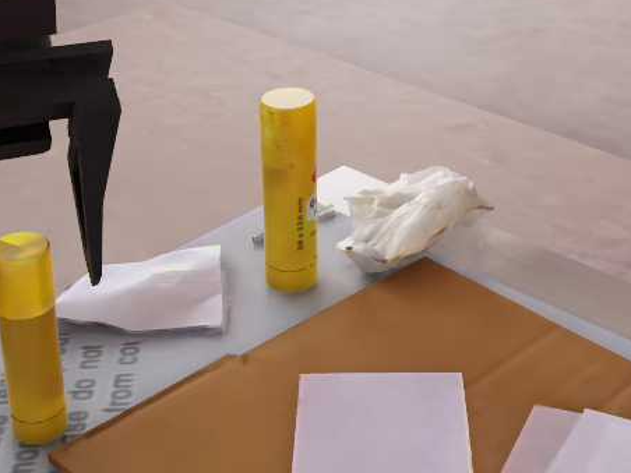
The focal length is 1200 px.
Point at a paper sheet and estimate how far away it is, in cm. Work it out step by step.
Location: (545, 426)
Endpoints: (520, 432), (562, 453)
Size in pixels = √((562 − 520)² + (453 − 432)²) = 47 px
True size ≈ 2.2 cm
Distance = focal length × true size ÷ size in pixels = 1200 × 2.2 ÷ 47 = 56.2 cm
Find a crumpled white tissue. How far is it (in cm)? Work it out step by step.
Location: (384, 235)
Endpoints: (337, 248), (471, 181)
Size in pixels = √((471 − 337)² + (248 − 181)²) = 150 px
True size ≈ 8.5 cm
Distance = focal length × true size ÷ size in pixels = 1200 × 8.5 ÷ 150 = 68.0 cm
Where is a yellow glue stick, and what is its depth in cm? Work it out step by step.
Location: (49, 409)
Endpoints: (5, 380), (62, 372)
Size in pixels = √((62 − 5)² + (380 − 372)²) = 58 px
True size ≈ 2.4 cm
Distance = focal length × true size ÷ size in pixels = 1200 × 2.4 ÷ 58 = 49.7 cm
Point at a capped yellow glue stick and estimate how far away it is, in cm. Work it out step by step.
Location: (284, 246)
Endpoints: (264, 226), (316, 224)
Size in pixels = √((316 − 264)² + (226 − 224)²) = 52 px
True size ≈ 2.9 cm
Distance = focal length × true size ÷ size in pixels = 1200 × 2.9 ÷ 52 = 66.9 cm
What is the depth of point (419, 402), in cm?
57.1
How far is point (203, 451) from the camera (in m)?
0.539
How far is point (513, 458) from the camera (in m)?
0.537
